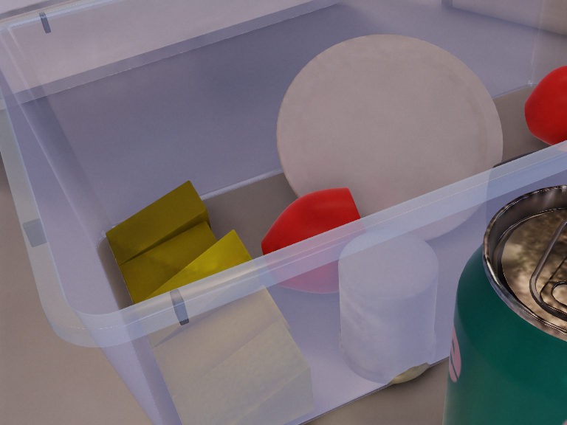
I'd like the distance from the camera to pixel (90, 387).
305 mm
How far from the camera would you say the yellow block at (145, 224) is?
358 mm
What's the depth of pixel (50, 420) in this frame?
295 mm
